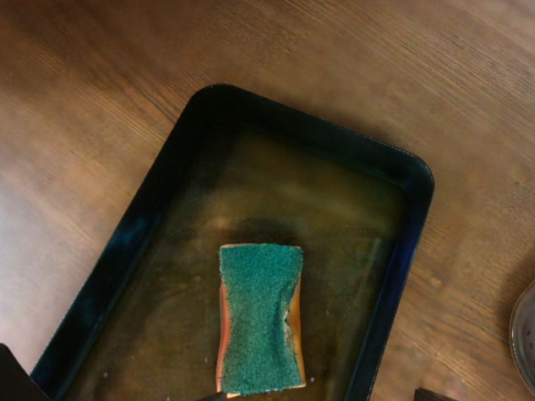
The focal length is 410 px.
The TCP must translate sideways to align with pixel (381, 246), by five centimetres right.
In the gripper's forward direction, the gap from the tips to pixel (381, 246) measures sixteen centimetres.
